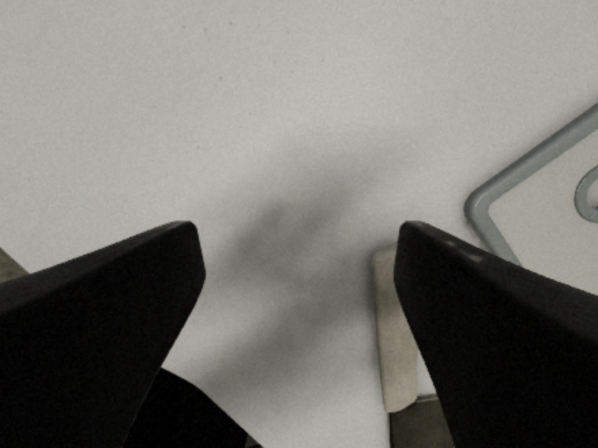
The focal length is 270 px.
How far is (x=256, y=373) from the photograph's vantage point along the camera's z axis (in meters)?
0.213

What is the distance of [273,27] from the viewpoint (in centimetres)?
16.0

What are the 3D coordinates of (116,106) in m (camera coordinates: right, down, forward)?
(-0.116, -0.076, 0.177)

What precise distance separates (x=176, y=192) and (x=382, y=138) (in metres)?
0.143

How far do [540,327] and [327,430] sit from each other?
24.7cm

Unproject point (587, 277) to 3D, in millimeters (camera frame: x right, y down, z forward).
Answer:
(197, 36, 169)

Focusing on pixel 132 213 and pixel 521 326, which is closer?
pixel 521 326

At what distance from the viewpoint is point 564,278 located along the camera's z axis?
0.558 ft

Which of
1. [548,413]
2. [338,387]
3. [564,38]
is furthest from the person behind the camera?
[338,387]

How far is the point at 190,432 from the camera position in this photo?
1.808ft

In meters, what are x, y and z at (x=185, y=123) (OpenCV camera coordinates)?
(-0.072, -0.066, 0.176)

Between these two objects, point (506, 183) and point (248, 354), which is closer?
point (506, 183)

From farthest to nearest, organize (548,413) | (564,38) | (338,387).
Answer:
(338,387)
(564,38)
(548,413)

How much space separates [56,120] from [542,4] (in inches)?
12.23

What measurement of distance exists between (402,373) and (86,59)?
0.964 ft

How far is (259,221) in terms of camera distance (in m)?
0.187

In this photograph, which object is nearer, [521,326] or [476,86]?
[521,326]

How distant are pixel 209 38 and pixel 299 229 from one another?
0.431 feet

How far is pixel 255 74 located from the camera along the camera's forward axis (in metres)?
0.166

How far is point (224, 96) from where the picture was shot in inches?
6.71

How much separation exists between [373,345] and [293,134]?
16.5 centimetres

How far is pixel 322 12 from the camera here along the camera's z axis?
6.15 inches

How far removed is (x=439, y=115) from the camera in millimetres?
163
